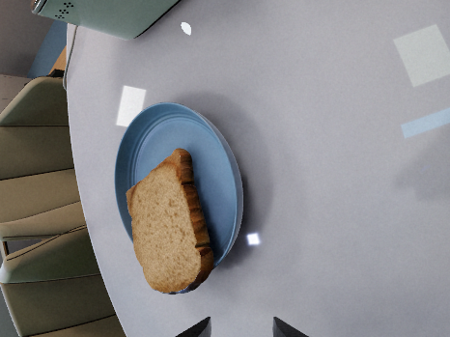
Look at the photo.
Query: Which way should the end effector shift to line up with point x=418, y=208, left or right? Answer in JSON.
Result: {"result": "right"}
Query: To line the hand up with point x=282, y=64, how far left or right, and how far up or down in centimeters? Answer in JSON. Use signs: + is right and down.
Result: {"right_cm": 4.0, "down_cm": -17.3}
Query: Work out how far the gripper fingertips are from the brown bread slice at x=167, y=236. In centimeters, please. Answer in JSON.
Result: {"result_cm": 17.0}
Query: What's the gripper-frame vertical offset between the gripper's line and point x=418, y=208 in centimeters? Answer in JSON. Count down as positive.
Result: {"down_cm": -4.0}
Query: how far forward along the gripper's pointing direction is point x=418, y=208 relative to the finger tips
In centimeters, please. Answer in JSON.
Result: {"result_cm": 6.5}
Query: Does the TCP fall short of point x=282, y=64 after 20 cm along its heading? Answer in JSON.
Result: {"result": false}
